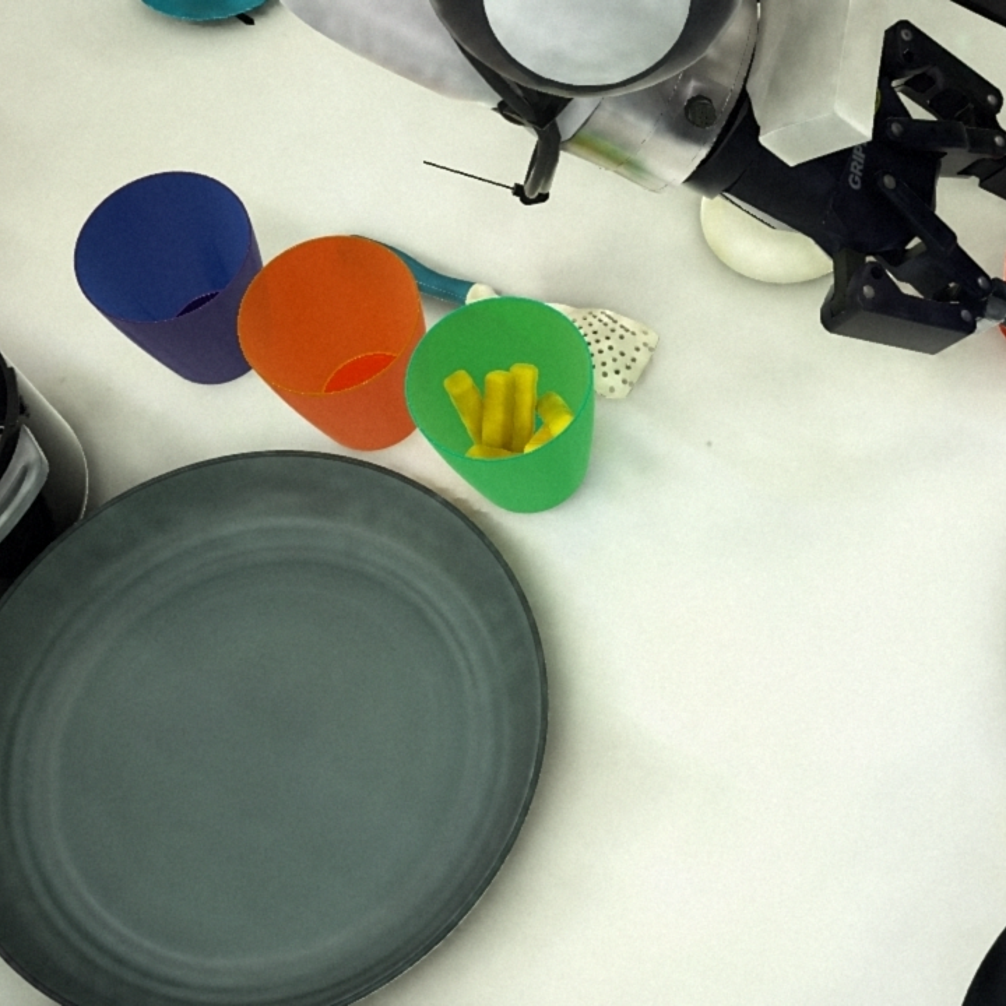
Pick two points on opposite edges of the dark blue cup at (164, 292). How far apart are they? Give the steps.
Actual size ≈ 8.3 cm
Edge pixels: (157, 360), (178, 170)
Size in the image = √((178 − 157)² + (360 − 170)²) = 191 px
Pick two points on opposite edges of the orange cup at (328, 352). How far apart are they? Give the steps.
Actual size ≈ 8.4 cm
Edge pixels: (322, 431), (339, 234)
Size in the image = √((339 − 322)² + (431 − 234)²) = 198 px
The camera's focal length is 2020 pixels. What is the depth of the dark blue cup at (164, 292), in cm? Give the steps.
Distance from the camera = focal length × actual size ÷ size in the image = 2020 × 8.3 ÷ 191 = 87.8 cm
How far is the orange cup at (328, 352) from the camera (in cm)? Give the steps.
Distance from the camera = focal length × actual size ÷ size in the image = 2020 × 8.4 ÷ 198 = 85.7 cm
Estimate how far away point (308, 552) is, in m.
0.88
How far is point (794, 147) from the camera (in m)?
0.71
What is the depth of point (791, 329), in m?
0.92
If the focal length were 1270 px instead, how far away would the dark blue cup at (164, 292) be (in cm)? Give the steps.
Distance from the camera = focal length × actual size ÷ size in the image = 1270 × 8.3 ÷ 191 = 55.2 cm
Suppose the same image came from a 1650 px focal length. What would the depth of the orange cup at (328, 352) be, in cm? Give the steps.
Distance from the camera = focal length × actual size ÷ size in the image = 1650 × 8.4 ÷ 198 = 70.0 cm
